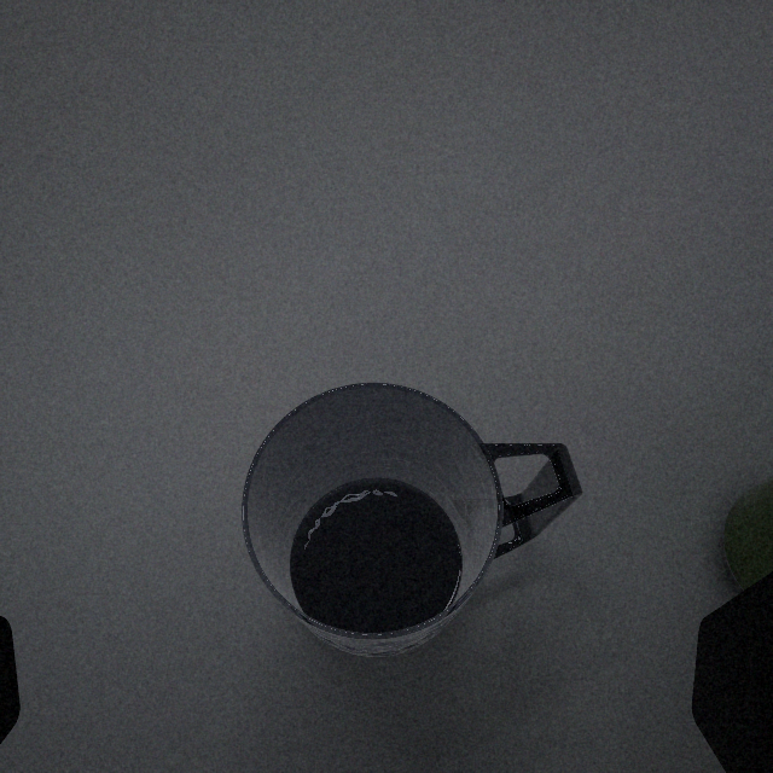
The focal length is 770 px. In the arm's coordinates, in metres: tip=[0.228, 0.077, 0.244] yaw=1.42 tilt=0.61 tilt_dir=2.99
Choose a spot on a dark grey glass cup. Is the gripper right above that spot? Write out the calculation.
Dark grey glass cup: pixel (350, 519)
Going straight down, the gripper lands at: (377, 700)
Error right in the image ~ -0.012 m
Error up in the image ~ 0.069 m
Image right, in the arm's axes = (cos(yaw), sin(yaw)) = (cos(1.42), sin(1.42)) = (0.150, 0.989)
Image up, in the arm's axes = (-sin(yaw), cos(yaw)) = (-0.989, 0.150)
Move = error right * image right + error up * image up = -0.012 * (0.150, 0.989) + 0.069 * (-0.989, 0.150) = (-0.070, -0.002) m
New position = tip + move = (0.228, 0.077) + (-0.070, -0.002) = (0.158, 0.075) m
Length of the move = sqrt((-0.070)**2 + (-0.002)**2) = 0.070 m
Lined up (within 0.02 m)? 0.070 >= 0.02, so no
